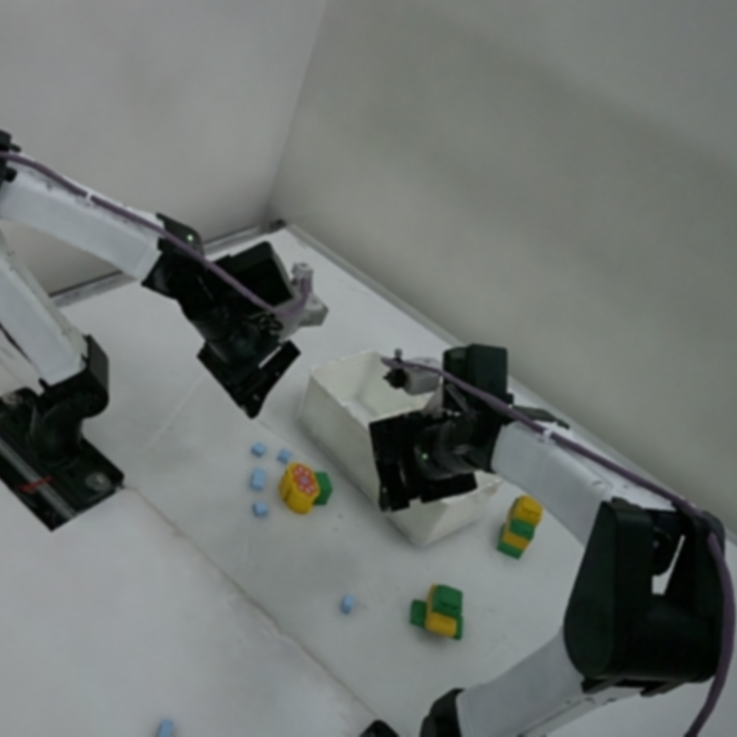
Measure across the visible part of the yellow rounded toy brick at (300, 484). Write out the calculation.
Physical size ≈ 6.4 cm
Opposite edges: (289, 509), (308, 467)
Apparent size = √((308 - 289)² + (509 - 467)²) = 46 px
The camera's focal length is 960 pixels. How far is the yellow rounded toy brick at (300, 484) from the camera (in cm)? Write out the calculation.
Distance from the camera = focal length × physical size / apparent size = 960 × 6.4 / 46 = 133.6 cm
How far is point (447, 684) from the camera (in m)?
1.11
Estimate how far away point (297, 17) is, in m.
1.64
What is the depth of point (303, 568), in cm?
119.1
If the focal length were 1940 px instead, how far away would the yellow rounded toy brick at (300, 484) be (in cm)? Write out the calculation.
Distance from the camera = focal length × physical size / apparent size = 1940 × 6.4 / 46 = 269.9 cm
